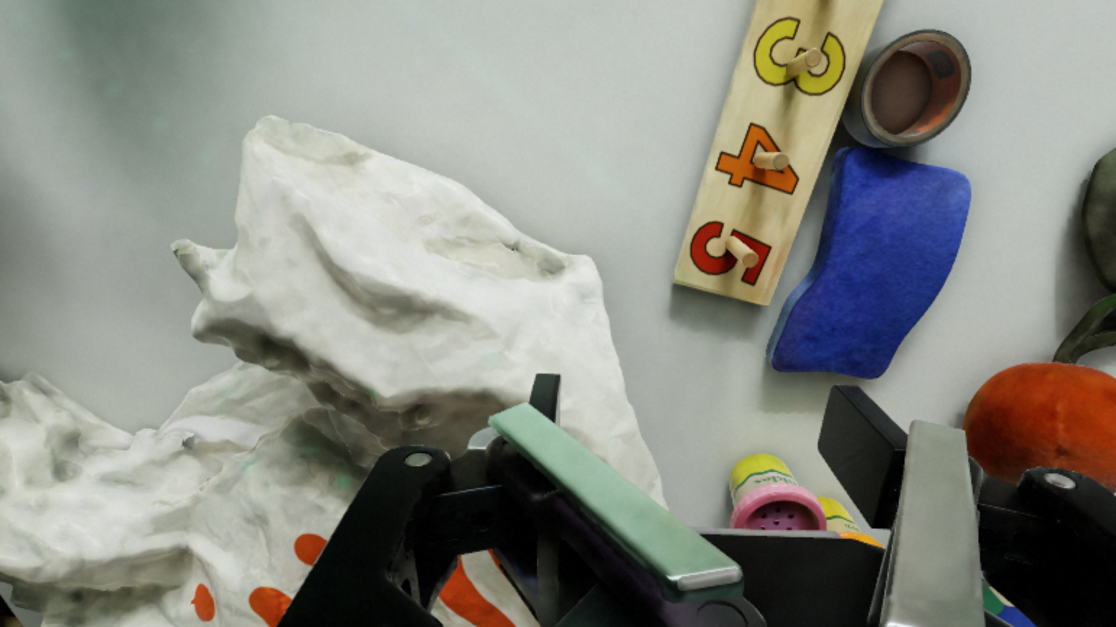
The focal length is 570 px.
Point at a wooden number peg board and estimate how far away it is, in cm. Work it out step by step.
Position in the image: (811, 19)
Edges: (744, 37), (853, 78)
Apparent size = √((853 − 744)² + (78 − 37)²) = 116 px
Real size ≈ 5.4 cm
Depth = focal length × real size / apparent size = 570 × 5.4 / 116 = 26.5 cm
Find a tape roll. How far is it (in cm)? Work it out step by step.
Position in the image: (954, 60)
Edges: (857, 70), (960, 109)
Apparent size = √((960 − 857)² + (109 − 70)²) = 110 px
Real size ≈ 4.8 cm
Depth = focal length × real size / apparent size = 570 × 4.8 / 110 = 24.9 cm
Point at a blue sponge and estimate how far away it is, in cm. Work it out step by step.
Position in the image: (841, 301)
Edges: (835, 373), (911, 162)
Apparent size = √((911 − 835)² + (373 − 162)²) = 224 px
Real size ≈ 10.8 cm
Depth = focal length × real size / apparent size = 570 × 10.8 / 224 = 27.5 cm
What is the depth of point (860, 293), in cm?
29.4
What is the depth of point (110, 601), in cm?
38.3
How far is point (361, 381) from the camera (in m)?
0.243
